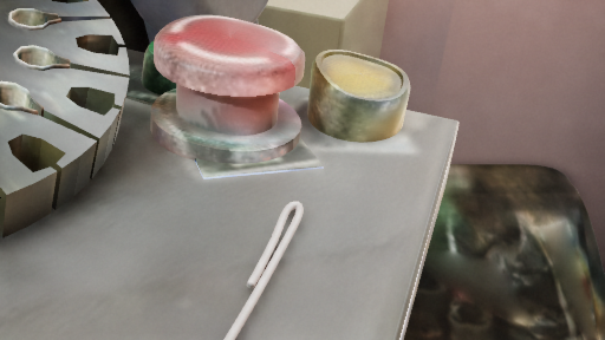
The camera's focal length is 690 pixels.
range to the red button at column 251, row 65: 17.1 centimetres
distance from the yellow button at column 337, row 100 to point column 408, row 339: 99.0 centimetres
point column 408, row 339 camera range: 112.7 centimetres
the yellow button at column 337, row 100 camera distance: 19.6 centimetres
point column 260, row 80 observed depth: 17.1 centimetres
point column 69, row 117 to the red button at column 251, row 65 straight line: 4.5 centimetres
